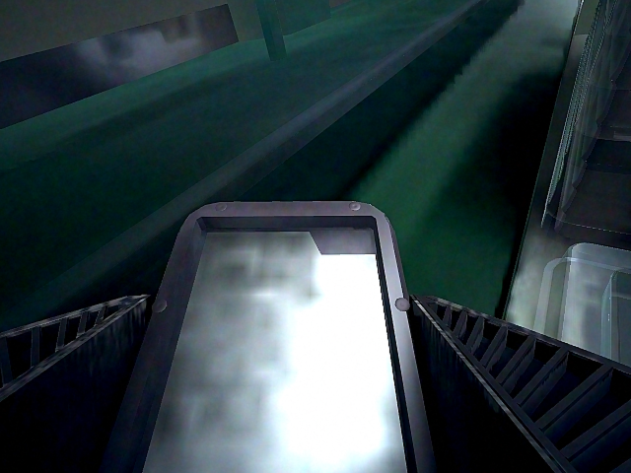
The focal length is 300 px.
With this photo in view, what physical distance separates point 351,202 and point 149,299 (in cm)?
5.1

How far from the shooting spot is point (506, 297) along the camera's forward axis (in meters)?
0.196

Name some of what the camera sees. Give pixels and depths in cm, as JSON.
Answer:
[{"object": "stacked tray", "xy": [620, 182], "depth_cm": 14.9}]

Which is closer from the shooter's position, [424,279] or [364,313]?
[364,313]

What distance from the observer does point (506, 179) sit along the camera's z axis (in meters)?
0.289

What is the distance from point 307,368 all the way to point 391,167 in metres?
0.322

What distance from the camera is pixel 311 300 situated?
6.5 centimetres

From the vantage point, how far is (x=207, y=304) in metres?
0.064

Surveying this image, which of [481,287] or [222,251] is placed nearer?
[222,251]

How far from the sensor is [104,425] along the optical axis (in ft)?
0.157

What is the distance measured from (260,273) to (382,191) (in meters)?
0.264

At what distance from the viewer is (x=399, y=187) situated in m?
0.313

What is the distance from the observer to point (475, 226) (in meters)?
0.250

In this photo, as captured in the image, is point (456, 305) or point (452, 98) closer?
point (456, 305)

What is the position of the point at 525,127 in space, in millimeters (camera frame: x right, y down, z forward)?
(247, -128, 358)

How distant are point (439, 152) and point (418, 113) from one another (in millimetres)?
128

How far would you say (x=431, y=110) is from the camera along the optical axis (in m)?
0.449

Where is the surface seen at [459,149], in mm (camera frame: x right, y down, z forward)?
(166, -100, 349)
